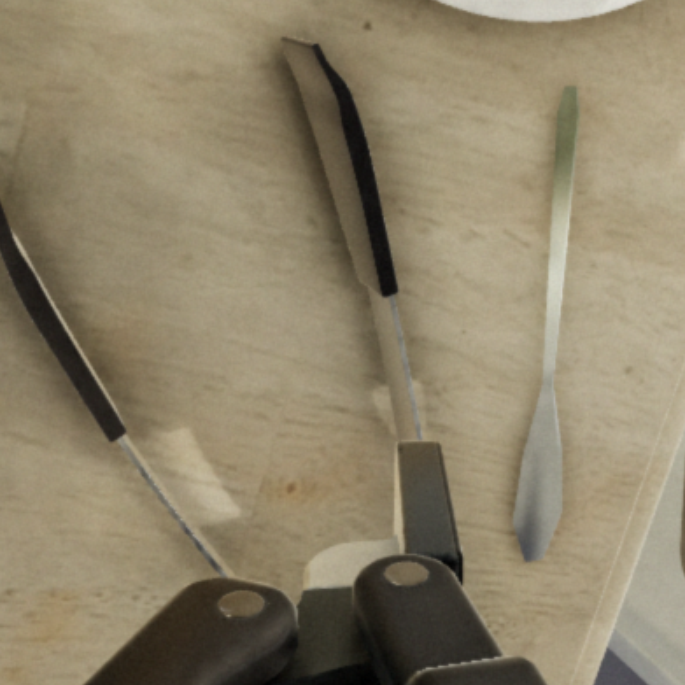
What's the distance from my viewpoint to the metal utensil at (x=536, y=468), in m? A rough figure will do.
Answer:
roughly 0.35 metres
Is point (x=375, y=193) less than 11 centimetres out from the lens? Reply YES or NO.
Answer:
NO
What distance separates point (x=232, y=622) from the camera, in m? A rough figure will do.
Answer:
roughly 0.11 metres
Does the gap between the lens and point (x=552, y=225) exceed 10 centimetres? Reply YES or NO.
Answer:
YES
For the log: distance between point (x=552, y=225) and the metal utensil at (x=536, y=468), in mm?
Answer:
roughly 80 millimetres
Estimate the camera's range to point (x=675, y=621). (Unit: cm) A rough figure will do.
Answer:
roughly 68 centimetres
